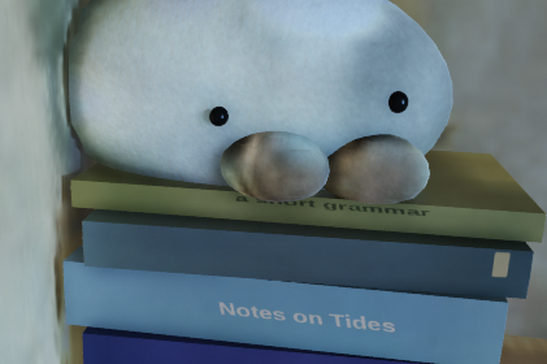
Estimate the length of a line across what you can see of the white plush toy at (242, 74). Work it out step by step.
Real span: about 17.1 cm
Edge pixels: (73, 39), (449, 117)
Span in the image = sqrt((449 - 73)^2 + (117 - 39)^2) = 384 px
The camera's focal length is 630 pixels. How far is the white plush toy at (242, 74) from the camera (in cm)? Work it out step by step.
Depth = focal length * real span / span in the image = 630 * 17.1 / 384 = 28.1 cm
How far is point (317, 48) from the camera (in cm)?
25.3
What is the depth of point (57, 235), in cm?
29.7
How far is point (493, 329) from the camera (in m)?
0.269
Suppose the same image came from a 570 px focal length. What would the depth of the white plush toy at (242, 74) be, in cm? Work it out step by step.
Depth = focal length * real span / span in the image = 570 * 17.1 / 384 = 25.4 cm
